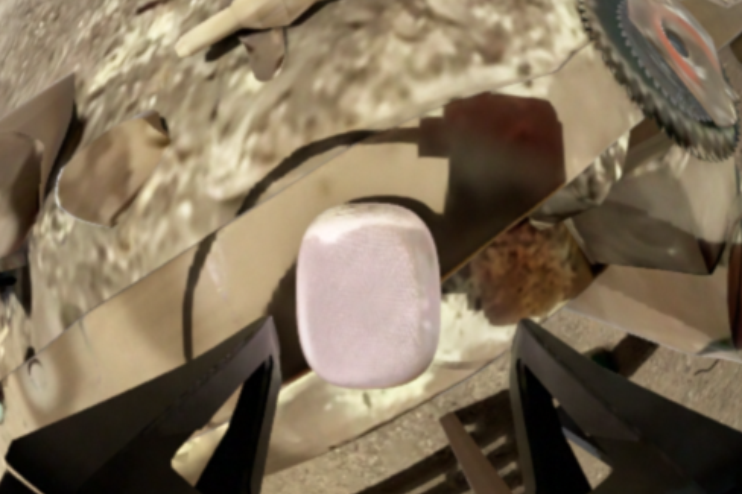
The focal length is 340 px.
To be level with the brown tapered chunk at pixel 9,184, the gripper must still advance 3 centimetres.
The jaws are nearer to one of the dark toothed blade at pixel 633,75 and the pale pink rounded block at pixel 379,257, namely the pale pink rounded block.
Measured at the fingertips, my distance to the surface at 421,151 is 8 centimetres.
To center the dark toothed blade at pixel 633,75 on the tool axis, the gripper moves 15 centimetres right and 8 centimetres up.
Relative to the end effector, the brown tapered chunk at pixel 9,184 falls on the left.
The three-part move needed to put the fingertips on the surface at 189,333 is 8 centimetres left, 2 centimetres down and 1 centimetre forward.
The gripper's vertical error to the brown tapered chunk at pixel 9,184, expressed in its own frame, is 5 centimetres up.
